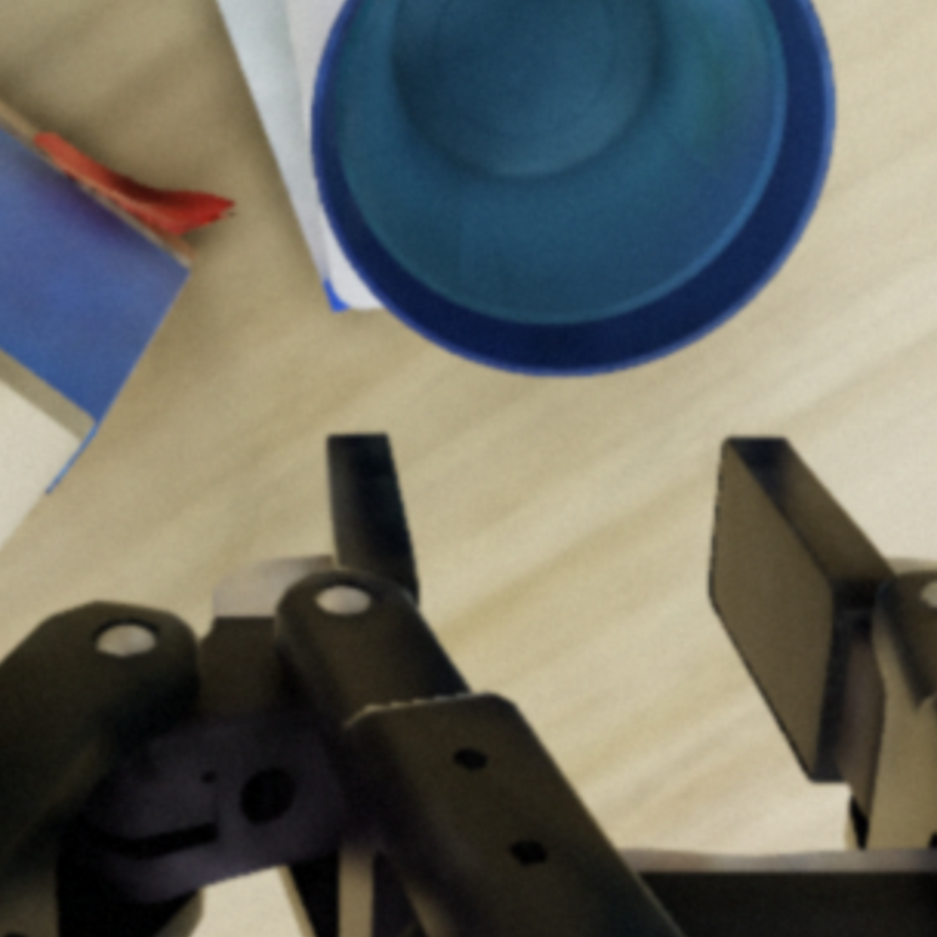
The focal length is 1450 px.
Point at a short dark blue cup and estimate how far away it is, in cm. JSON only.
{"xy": [645, 100], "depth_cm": 28.4}
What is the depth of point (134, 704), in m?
0.109
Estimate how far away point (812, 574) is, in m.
0.138
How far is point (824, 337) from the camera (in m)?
0.330
